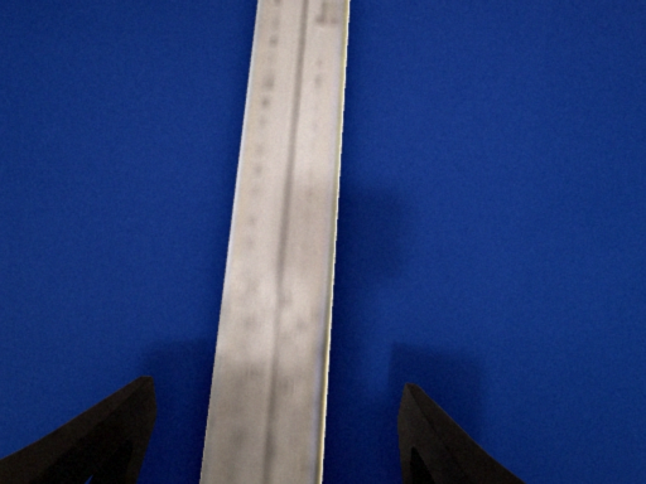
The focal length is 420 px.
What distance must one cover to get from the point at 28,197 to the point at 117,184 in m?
0.032

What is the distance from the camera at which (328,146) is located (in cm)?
15.6

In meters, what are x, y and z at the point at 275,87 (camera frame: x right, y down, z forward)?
(-0.018, -0.060, 0.161)

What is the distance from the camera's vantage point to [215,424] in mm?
132

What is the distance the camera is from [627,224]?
16.2 centimetres

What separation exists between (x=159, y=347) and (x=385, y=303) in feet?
0.263

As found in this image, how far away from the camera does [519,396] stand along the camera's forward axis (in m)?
0.145

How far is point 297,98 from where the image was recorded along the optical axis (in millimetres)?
160

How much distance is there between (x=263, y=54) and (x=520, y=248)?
0.124m

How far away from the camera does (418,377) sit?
145 mm

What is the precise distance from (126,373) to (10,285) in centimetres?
5.2

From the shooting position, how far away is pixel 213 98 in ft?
0.544

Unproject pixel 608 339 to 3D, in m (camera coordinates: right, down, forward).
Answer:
(0.104, 0.035, 0.151)

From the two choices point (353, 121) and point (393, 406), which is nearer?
point (393, 406)

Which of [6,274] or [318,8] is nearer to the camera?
[6,274]

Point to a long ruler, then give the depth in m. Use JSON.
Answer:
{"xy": [280, 173], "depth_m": 0.153}

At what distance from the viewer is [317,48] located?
166 mm
